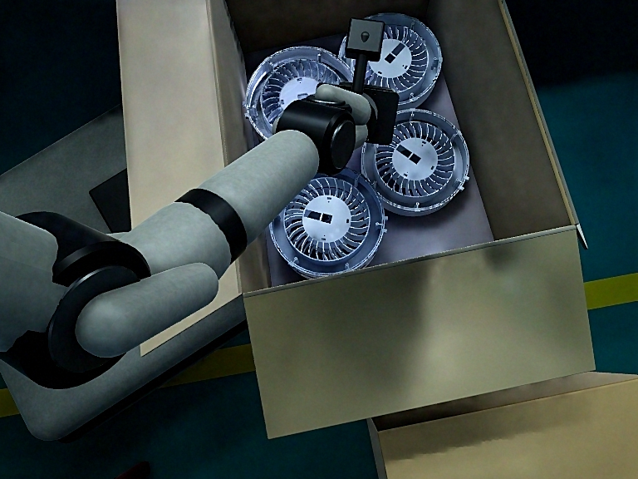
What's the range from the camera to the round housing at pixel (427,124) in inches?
31
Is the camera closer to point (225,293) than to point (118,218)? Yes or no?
yes
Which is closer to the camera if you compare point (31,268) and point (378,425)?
point (31,268)
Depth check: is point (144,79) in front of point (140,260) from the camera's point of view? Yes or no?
no
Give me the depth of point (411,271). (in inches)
21
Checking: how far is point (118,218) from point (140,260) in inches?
26
